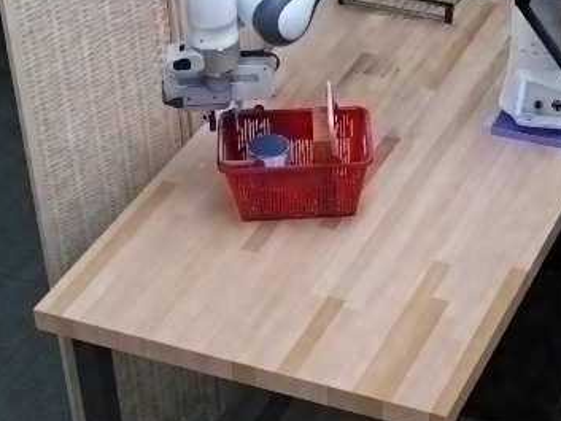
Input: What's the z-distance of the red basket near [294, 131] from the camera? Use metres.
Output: 3.1 meters.
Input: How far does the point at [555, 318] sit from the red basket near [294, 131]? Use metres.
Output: 1.1 meters.
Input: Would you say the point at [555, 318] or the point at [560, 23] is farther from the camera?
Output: The point at [555, 318].
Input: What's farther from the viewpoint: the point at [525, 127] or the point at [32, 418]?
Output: The point at [32, 418].
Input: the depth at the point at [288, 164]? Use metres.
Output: 3.0 meters.
